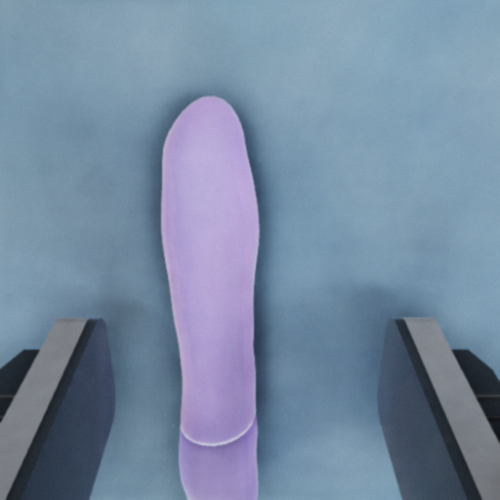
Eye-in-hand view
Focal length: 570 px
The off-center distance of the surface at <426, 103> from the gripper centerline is 28 mm to the right.
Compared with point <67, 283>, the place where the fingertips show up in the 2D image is lower.
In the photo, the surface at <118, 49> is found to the left of the gripper.
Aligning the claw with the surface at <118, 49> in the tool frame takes 19 mm to the left and 50 mm up.
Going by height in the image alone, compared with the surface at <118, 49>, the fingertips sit lower.
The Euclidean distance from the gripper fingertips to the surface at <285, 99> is 46 mm.
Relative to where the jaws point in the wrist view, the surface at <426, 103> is 42 mm up.
